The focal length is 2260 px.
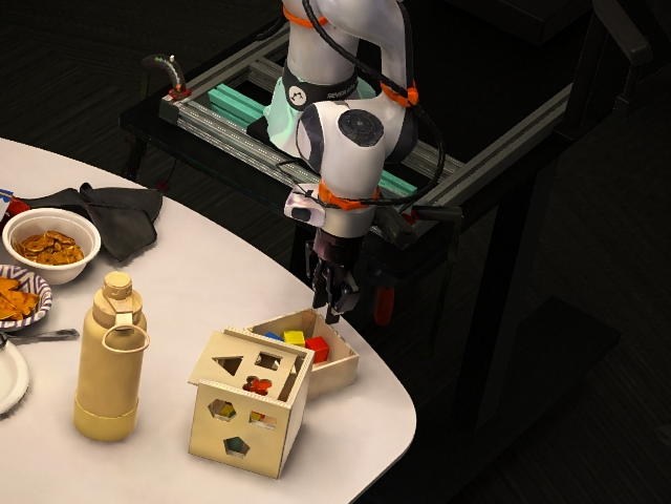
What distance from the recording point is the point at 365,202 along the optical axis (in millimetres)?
3297

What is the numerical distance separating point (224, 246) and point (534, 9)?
0.822 meters

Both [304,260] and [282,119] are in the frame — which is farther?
[304,260]

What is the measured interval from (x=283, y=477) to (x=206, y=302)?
0.405 meters

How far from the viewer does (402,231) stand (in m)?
3.366

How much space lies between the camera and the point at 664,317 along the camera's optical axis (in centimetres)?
500.5

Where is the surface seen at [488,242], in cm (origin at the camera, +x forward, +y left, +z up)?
(512.9, -34.7, 2.3)

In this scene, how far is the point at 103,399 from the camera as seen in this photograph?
128.50 inches

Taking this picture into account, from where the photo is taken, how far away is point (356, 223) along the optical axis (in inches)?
130.85

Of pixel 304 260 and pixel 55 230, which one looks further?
pixel 304 260

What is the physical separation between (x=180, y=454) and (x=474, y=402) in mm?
1183

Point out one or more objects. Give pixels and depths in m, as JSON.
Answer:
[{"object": "black cloth", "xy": [133, 228], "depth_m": 3.674}, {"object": "white bowl", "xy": [49, 217], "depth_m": 3.636}, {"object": "beige water bottle", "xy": [108, 420], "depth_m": 3.287}]

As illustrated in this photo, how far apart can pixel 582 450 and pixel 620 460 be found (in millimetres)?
79

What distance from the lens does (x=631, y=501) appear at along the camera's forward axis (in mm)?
4513

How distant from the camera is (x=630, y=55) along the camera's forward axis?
324.4cm

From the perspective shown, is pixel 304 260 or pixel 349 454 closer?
pixel 349 454

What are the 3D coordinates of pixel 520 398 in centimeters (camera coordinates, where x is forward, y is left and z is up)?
(453.1, -37.2, -29.4)

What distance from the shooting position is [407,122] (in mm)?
3362
